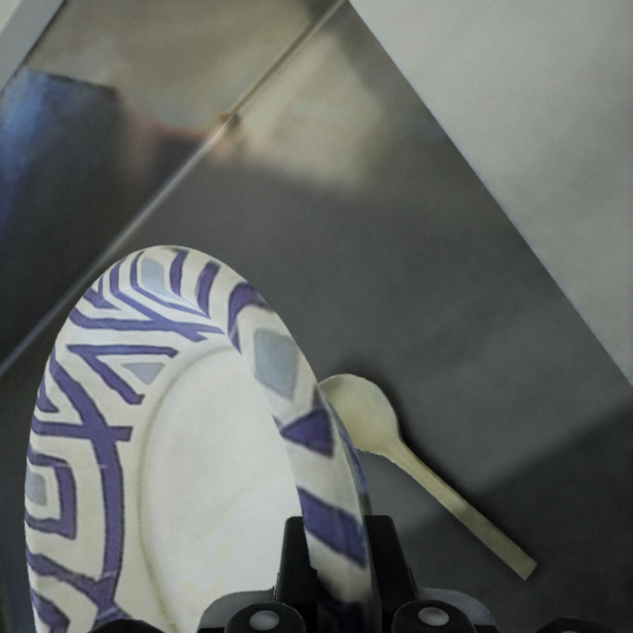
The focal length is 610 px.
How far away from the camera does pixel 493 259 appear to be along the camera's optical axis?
32.8 centimetres

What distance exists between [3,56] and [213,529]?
307mm

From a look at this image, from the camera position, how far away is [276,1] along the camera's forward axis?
15.68 inches

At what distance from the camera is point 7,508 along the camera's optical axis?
0.564 metres

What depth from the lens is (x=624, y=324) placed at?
13.5 centimetres

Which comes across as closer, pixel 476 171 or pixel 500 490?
pixel 476 171

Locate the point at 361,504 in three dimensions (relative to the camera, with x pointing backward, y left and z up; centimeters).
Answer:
(-13.9, -1.0, -4.3)

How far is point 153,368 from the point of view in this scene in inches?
7.85

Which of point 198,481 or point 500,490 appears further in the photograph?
point 500,490

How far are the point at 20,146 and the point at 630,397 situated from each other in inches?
15.53

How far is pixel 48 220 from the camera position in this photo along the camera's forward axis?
46.9 cm

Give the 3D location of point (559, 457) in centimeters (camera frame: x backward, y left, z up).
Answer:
(-29.5, -11.7, -6.8)

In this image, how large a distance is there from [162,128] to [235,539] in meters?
0.344

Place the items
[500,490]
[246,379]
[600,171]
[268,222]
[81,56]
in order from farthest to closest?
[268,222], [81,56], [500,490], [246,379], [600,171]

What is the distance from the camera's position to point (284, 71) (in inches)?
17.21

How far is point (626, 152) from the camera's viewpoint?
0.460ft

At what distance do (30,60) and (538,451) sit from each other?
0.360 meters
